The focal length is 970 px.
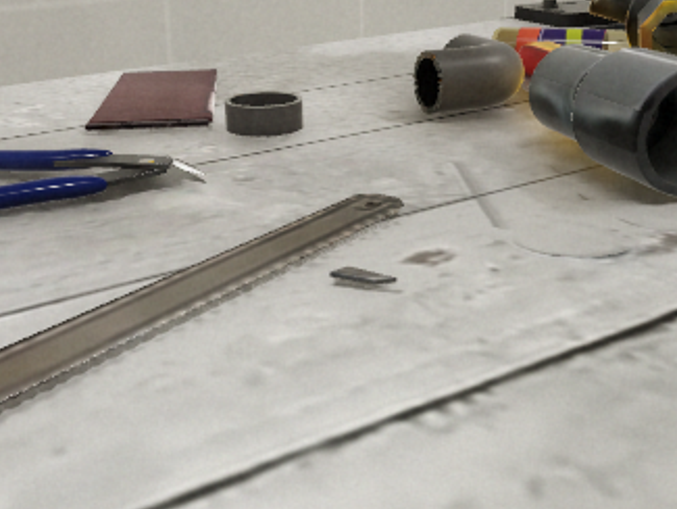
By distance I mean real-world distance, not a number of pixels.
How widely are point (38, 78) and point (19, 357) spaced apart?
2.697 feet

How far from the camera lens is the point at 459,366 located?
0.21 m

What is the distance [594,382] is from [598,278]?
58mm

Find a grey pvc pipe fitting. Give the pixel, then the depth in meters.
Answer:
(436, 86), 0.443 meters

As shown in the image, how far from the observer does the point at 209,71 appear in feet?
1.66

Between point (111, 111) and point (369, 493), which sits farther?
point (111, 111)

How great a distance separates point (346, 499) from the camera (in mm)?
163

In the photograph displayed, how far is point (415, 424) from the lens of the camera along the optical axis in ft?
0.61

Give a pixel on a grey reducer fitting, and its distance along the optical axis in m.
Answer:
(623, 124), 0.303 m

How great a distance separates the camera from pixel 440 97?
419 millimetres

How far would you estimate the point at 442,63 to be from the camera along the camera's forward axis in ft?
1.37

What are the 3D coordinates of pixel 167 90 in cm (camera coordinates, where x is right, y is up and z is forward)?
(-8.3, 7.9, 46.5)

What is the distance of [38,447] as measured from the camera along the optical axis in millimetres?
178

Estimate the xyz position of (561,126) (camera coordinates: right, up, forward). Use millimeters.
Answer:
(80, 46, 353)

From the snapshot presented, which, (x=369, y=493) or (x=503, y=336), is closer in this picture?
(x=369, y=493)

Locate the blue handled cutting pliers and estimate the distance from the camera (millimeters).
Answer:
[17,159], 343 millimeters

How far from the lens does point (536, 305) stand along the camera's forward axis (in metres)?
0.24

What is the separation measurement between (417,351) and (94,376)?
0.229 feet

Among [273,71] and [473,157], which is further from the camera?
[273,71]

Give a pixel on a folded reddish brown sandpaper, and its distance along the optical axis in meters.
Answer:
(121, 103), 0.443 meters

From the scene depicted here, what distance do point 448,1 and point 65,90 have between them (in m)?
0.94
